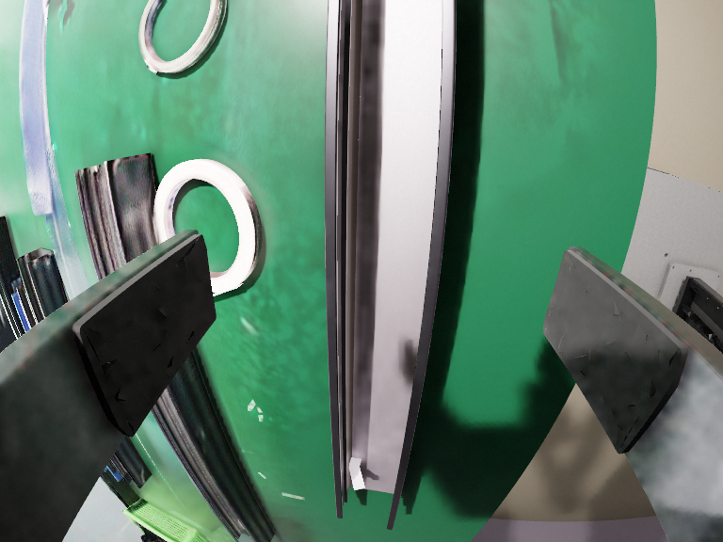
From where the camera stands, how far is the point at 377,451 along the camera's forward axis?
282mm

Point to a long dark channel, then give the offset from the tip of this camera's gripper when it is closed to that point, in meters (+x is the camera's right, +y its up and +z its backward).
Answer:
[370,392], offset (0.002, -0.091, -0.174)

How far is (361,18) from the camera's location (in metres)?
0.154

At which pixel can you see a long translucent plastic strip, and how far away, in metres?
(72,266), 0.325 metres

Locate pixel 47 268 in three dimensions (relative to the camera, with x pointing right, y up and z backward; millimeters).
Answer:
(-429, 3, -323)

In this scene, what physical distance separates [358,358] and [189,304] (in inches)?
7.25

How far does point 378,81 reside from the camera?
0.168 metres

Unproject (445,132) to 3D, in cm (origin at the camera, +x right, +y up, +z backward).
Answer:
(3.5, 5.8, -13.2)

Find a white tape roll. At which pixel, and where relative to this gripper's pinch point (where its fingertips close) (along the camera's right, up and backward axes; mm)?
(238, 194), offset (-87, 55, -133)

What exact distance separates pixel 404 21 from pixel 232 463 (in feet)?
1.532

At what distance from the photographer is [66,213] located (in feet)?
0.960

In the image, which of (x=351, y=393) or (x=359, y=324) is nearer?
(x=359, y=324)

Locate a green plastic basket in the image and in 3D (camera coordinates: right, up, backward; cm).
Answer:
[155,515], at (-56.3, -66.9, -63.7)

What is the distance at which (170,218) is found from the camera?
0.246m

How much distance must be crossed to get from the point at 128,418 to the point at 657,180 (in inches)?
32.09

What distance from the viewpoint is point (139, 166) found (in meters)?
0.219

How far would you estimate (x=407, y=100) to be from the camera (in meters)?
0.170

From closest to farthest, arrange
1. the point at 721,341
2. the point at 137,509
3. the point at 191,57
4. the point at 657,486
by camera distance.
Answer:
1. the point at 657,486
2. the point at 191,57
3. the point at 721,341
4. the point at 137,509

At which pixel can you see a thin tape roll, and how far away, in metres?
[152, 8], 0.175 metres

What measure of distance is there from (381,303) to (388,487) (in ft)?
0.727

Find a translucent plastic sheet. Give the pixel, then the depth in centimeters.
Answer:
[37, 110], 25.3 centimeters

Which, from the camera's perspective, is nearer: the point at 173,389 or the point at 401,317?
the point at 401,317

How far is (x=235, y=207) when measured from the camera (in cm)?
21.6
